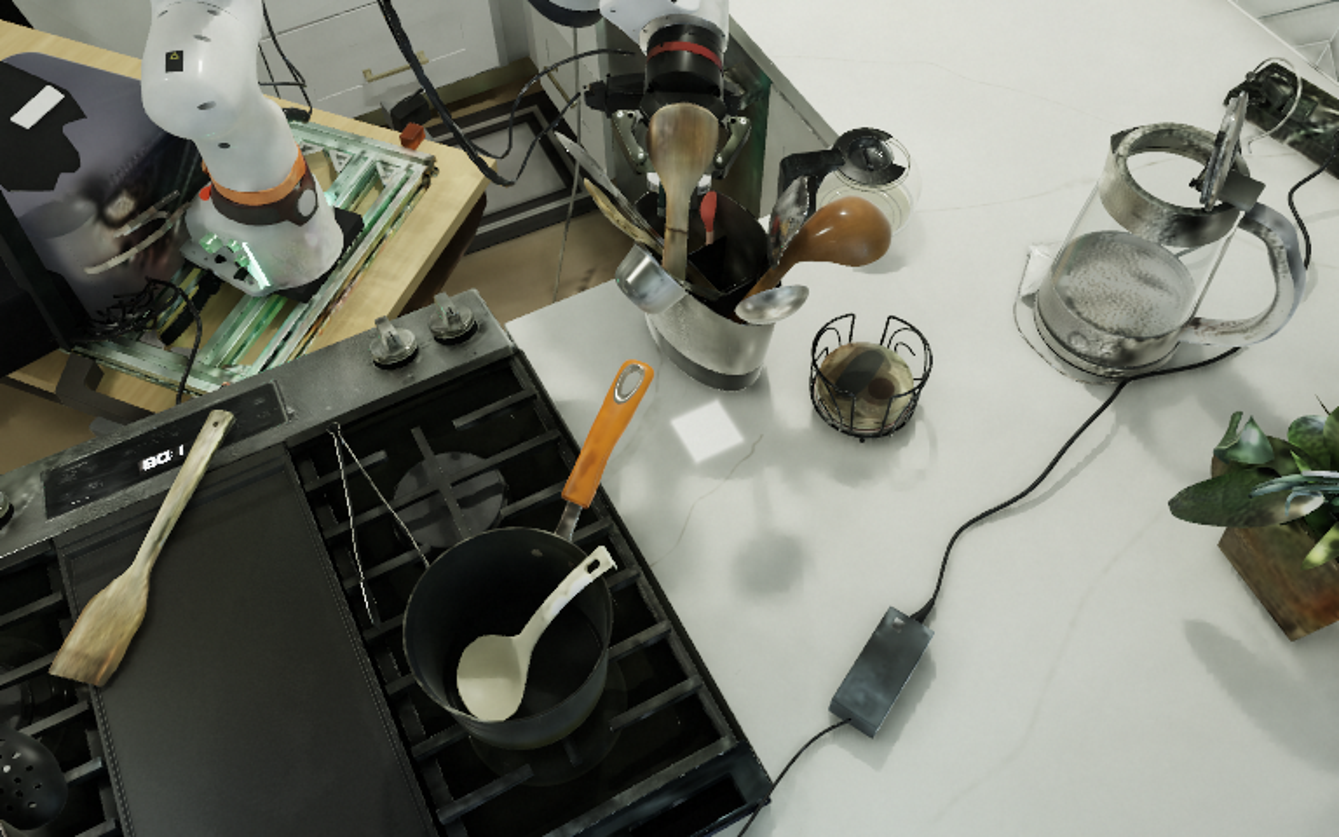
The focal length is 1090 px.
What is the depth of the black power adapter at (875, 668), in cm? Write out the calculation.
True size ≈ 4.7 cm
Edge pixels: (857, 657), (904, 686)
Size in the image = √((904 − 857)² + (686 − 657)²) = 55 px
Distance from the camera = focal length × true size ÷ size in the image = 1090 × 4.7 ÷ 55 = 93.1 cm
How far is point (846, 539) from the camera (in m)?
1.086
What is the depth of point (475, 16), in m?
2.530
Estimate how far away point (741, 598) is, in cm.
105.2
